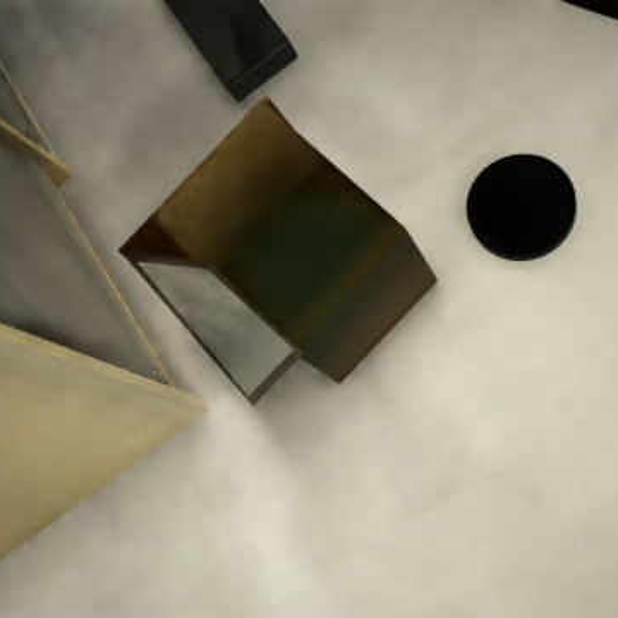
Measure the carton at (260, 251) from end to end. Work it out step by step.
Actual size ≈ 19.6 cm
Endpoints: (185, 180), (367, 353)
Size in pixels = sqrt((367 - 185)^2 + (353 - 180)^2) = 251 px
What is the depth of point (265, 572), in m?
0.779
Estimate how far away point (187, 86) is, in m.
0.902
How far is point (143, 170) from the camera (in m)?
0.896
